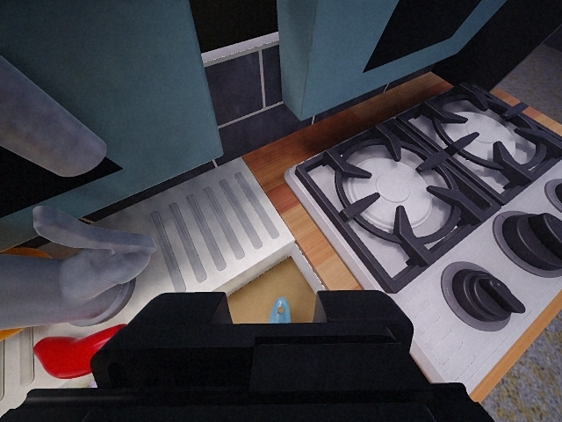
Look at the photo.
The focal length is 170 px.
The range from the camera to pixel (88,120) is 7 centimeters.
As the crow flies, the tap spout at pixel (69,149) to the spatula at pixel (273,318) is 14 centimeters.
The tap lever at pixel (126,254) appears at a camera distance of 11 centimeters.
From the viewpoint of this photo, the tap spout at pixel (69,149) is 5 centimeters away.
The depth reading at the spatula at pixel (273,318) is 13 centimeters.
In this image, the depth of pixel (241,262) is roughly 15 centimeters.
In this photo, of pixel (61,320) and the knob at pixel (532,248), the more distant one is the knob at pixel (532,248).
